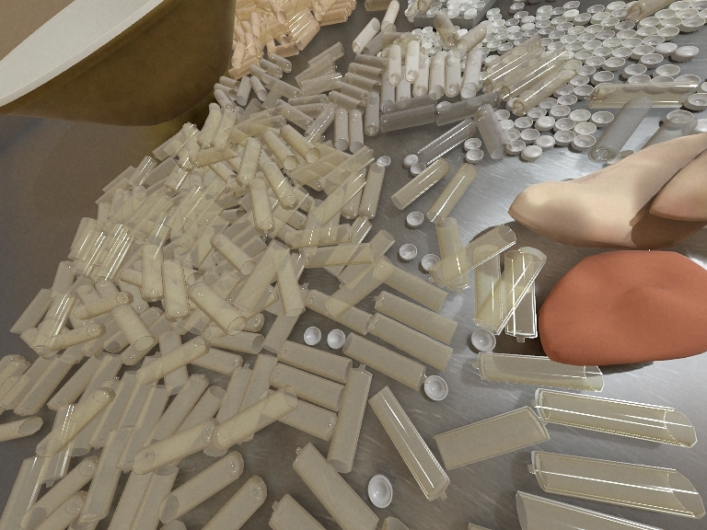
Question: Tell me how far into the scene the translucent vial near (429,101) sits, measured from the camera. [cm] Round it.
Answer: 21

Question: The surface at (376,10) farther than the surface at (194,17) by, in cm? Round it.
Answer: 8

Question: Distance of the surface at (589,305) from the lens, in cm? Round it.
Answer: 11

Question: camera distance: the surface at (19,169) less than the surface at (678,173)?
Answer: No

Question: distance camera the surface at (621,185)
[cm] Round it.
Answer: 11

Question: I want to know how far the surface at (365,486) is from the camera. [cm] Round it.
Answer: 13

